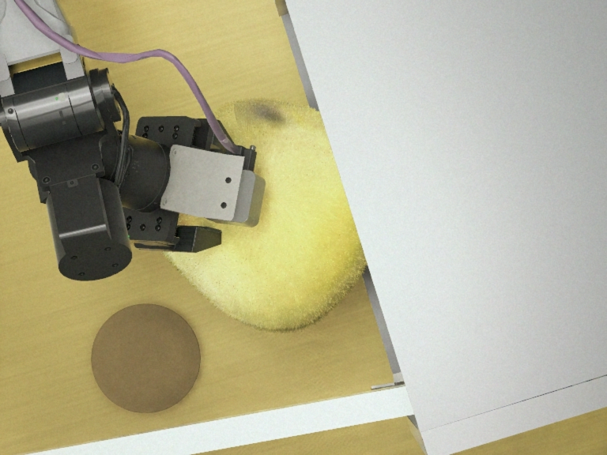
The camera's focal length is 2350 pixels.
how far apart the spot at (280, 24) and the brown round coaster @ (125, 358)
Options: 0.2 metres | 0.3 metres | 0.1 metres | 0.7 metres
0.3 metres
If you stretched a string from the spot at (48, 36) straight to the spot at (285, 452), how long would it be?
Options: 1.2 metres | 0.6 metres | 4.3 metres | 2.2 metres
0.6 metres
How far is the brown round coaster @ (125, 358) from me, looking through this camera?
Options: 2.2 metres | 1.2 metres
2.2 metres
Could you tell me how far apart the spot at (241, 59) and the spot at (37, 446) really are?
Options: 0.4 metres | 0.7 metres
0.4 metres
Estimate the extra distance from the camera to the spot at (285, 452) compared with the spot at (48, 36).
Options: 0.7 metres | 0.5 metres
0.5 metres
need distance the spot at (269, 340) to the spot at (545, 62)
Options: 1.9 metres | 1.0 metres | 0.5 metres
1.0 metres
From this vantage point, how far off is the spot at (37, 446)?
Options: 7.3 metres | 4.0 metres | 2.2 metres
2.2 metres
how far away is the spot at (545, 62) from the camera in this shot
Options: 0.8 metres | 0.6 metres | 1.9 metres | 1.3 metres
1.3 metres
